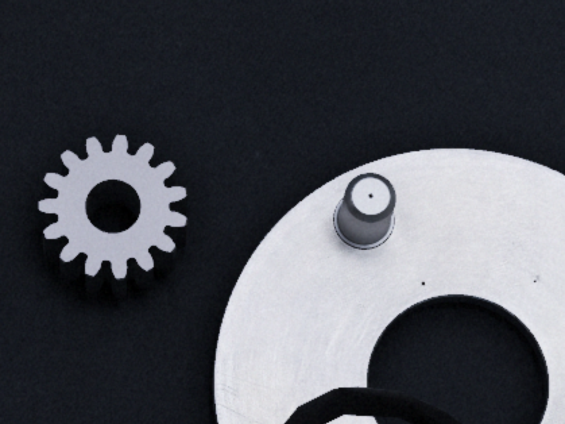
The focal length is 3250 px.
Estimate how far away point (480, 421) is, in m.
0.918
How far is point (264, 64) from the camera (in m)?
0.941
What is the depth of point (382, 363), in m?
0.921
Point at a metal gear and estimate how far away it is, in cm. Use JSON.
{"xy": [162, 201], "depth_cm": 90.6}
